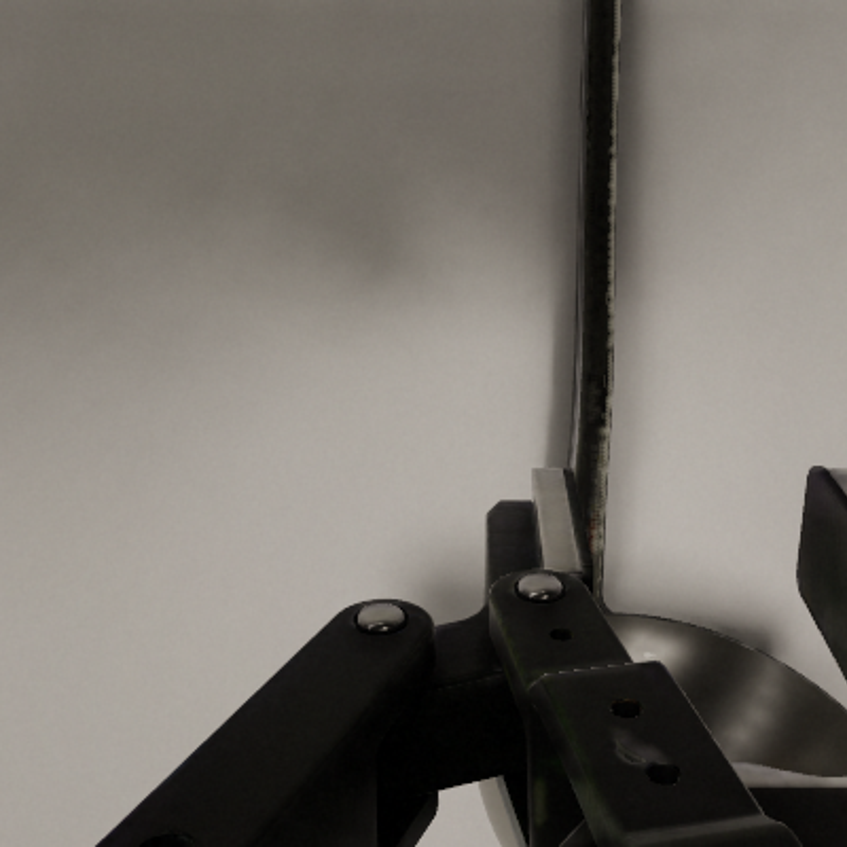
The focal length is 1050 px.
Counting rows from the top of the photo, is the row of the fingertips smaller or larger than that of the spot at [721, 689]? The row number is smaller for the fingertips.
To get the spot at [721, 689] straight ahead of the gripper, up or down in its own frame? Move the gripper down.
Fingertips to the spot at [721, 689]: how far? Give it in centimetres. Looks like 10.5 centimetres.
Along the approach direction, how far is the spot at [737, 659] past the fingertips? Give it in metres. Around 0.069 metres forward.
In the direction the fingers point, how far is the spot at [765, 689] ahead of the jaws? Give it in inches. 2.5 inches along the approach axis.
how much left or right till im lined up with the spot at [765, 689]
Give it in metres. Roughly 0.036 metres to the right.
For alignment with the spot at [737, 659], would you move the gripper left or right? Pretty sure it's right.
